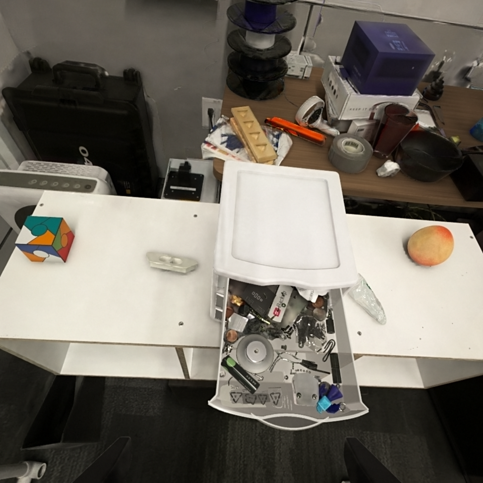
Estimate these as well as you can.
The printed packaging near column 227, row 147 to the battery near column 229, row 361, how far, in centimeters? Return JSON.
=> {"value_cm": 64.2}
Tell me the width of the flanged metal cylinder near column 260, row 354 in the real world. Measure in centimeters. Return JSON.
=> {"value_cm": 4.6}
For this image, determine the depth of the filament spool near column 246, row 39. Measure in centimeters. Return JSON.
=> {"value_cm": 91.6}
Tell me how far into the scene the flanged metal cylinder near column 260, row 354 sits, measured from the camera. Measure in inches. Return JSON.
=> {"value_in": 13.9}
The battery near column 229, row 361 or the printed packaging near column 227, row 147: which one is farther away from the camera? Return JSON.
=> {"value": "printed packaging"}
